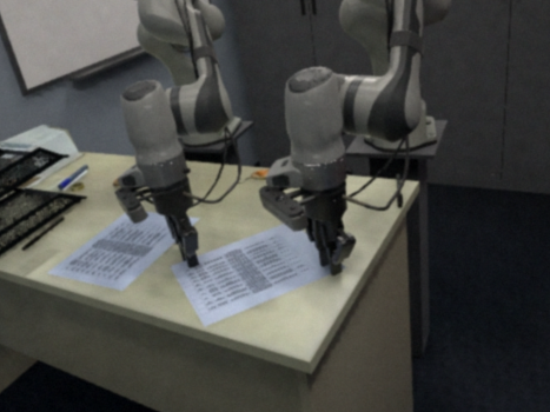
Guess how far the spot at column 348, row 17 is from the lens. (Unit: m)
1.23
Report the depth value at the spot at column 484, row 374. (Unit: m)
1.66
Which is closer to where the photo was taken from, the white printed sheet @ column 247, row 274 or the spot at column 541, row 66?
white printed sheet @ column 247, row 274
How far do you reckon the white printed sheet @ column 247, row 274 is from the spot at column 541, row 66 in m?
1.88
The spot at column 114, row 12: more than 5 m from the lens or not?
no
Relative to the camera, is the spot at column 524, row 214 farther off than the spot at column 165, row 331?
yes
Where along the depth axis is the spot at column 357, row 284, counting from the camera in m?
0.93
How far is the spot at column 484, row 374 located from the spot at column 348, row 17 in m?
1.15
